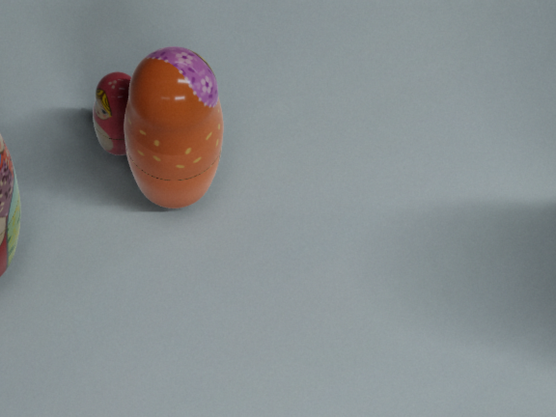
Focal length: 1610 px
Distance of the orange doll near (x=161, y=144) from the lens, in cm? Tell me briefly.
Around 65.7 cm.
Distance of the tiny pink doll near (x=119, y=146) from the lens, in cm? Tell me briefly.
Approximately 71.3 cm.
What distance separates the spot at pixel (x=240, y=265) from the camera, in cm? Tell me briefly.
About 70.3 cm.
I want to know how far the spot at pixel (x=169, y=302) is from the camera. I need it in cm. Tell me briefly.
About 69.3 cm from the camera.
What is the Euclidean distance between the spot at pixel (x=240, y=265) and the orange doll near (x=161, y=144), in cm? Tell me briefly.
Roughly 7.5 cm in a straight line.
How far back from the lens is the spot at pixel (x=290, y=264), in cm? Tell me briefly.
70.5 cm, roughly.
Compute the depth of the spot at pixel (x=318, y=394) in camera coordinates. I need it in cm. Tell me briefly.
I'd estimate 67.7 cm.
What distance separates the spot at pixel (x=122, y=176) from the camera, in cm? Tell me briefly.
Estimated at 72.1 cm.
